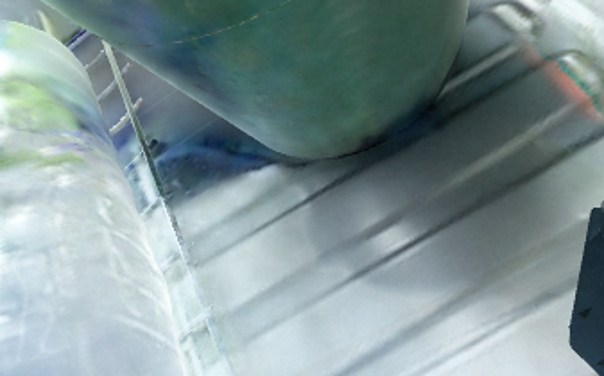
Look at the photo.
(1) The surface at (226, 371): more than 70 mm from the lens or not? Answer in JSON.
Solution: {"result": true}
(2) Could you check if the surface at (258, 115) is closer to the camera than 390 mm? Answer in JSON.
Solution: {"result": true}
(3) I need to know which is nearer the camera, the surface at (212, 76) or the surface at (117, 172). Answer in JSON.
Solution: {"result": "surface at (212, 76)"}
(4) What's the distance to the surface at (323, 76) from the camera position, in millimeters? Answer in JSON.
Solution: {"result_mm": 141}
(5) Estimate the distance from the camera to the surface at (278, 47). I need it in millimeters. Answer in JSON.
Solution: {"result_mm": 126}
